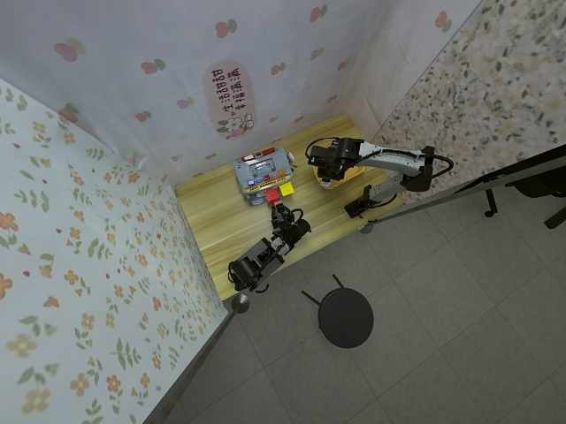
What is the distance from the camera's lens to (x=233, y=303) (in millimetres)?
1582

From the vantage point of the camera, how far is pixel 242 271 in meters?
0.546

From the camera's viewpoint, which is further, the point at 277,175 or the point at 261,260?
the point at 277,175

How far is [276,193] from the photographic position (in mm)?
909

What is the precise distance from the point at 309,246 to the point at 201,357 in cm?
59.5

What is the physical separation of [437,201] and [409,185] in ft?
1.478

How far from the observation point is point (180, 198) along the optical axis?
99.3 cm

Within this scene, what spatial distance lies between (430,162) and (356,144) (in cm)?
23.9

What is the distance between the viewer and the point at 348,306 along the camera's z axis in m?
1.187

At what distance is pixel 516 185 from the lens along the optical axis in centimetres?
140.7

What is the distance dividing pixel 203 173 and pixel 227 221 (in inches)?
10.69

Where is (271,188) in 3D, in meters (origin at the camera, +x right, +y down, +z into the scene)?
(-0.052, -0.102, 0.904)

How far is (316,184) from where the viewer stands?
1.034m

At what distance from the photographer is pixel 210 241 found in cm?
95.7

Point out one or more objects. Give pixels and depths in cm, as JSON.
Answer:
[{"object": "toy garage", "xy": [266, 185], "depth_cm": 88.9}]

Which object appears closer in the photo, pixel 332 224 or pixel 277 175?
pixel 277 175

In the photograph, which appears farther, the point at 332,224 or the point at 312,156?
the point at 332,224

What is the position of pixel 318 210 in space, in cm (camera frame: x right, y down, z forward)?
(17.5, -0.6, 100.7)
